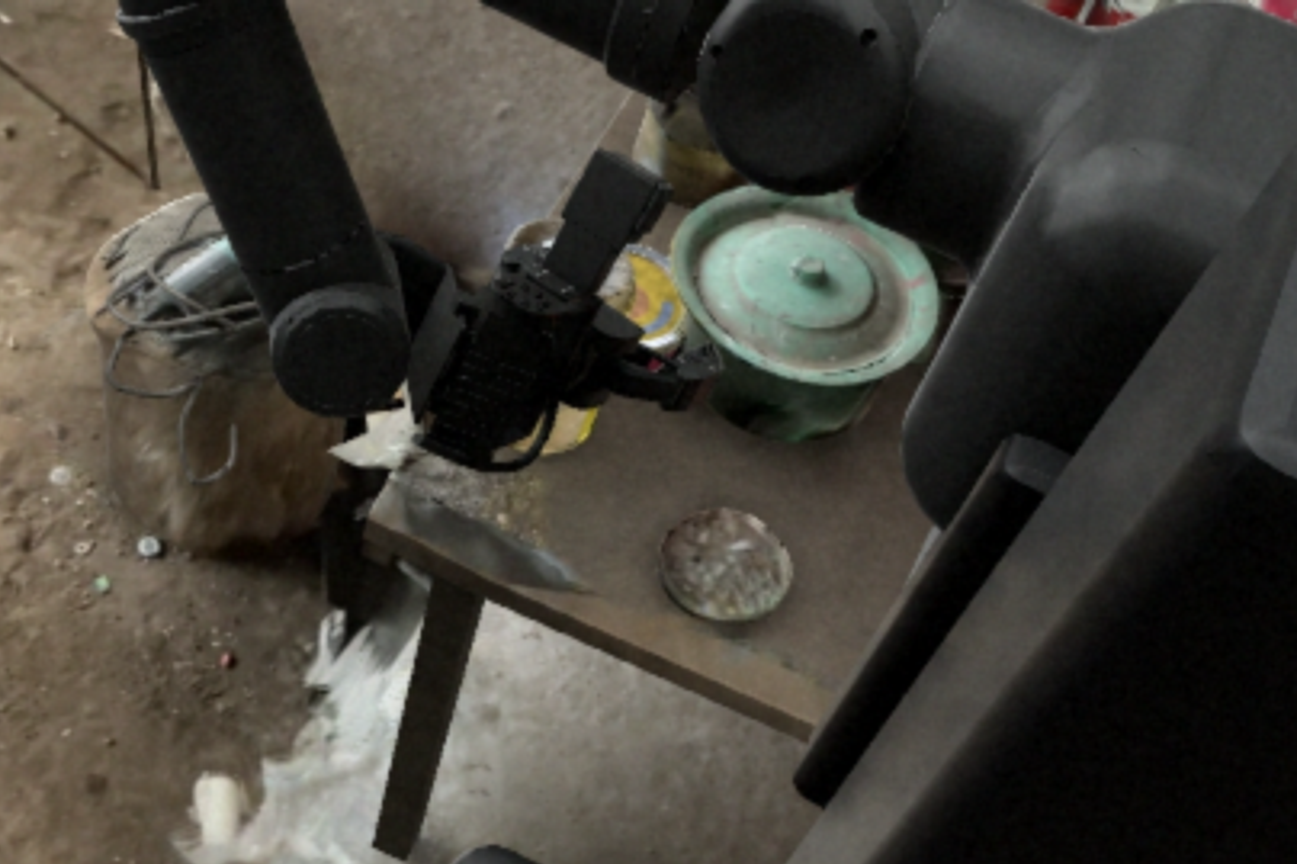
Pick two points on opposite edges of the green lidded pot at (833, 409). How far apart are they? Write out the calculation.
Physical size ≈ 20.0 cm
Opposite edges: (687, 314), (937, 314)
Size in the image = 937 - 687 = 250 px
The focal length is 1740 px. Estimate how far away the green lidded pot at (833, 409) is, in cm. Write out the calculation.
Distance = focal length · physical size / size in the image = 1740 · 20.0 / 250 = 139.2 cm
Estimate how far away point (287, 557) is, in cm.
210.4
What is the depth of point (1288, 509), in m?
0.40
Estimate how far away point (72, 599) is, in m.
2.04
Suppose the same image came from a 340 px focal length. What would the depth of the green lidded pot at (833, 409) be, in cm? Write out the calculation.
Distance = focal length · physical size / size in the image = 340 · 20.0 / 250 = 27.2 cm
